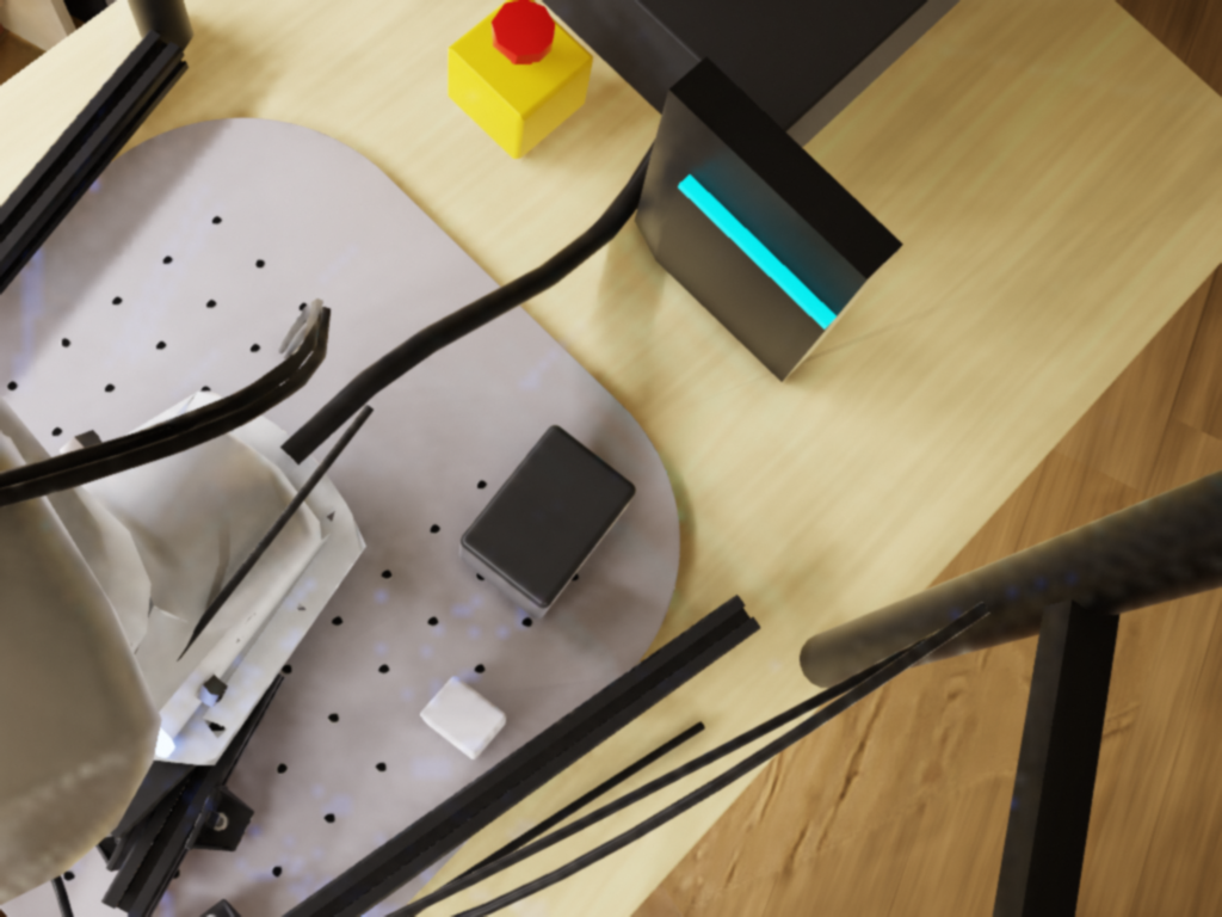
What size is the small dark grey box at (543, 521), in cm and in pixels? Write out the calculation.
Physical span ≈ 10.0 cm
Edge pixels: (494, 586), (596, 455)
Span in the image = √((596 − 494)² + (586 − 455)²) = 166 px
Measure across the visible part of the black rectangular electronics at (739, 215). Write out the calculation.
Physical span ≈ 14.9 cm
Edge pixels: (656, 135), (843, 314)
Span in the image = √((843 − 656)² + (314 − 135)²) = 259 px
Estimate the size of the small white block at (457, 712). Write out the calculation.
Physical span ≈ 4.0 cm
Edge pixels: (435, 695), (491, 738)
Span in the image = √((491 − 435)² + (738 − 695)²) = 71 px
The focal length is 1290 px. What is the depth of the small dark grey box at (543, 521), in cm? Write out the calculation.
Depth = focal length × physical span ÷ span in the image = 1290 × 10.0 ÷ 166 = 77.7 cm
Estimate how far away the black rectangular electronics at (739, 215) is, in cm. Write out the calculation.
Depth = focal length × physical span ÷ span in the image = 1290 × 14.9 ÷ 259 = 74.2 cm
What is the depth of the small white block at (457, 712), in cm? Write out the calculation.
Depth = focal length × physical span ÷ span in the image = 1290 × 4.0 ÷ 71 = 72.7 cm
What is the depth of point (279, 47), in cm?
87.3
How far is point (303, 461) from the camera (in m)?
0.752
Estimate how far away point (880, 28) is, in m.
0.830
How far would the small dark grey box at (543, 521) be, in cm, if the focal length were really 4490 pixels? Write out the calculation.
Depth = focal length × physical span ÷ span in the image = 4490 × 10.0 ÷ 166 = 270.5 cm
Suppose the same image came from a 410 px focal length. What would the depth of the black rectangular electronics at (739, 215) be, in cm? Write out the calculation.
Depth = focal length × physical span ÷ span in the image = 410 × 14.9 ÷ 259 = 23.6 cm
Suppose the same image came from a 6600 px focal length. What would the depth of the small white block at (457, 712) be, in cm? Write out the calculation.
Depth = focal length × physical span ÷ span in the image = 6600 × 4.0 ÷ 71 = 371.8 cm
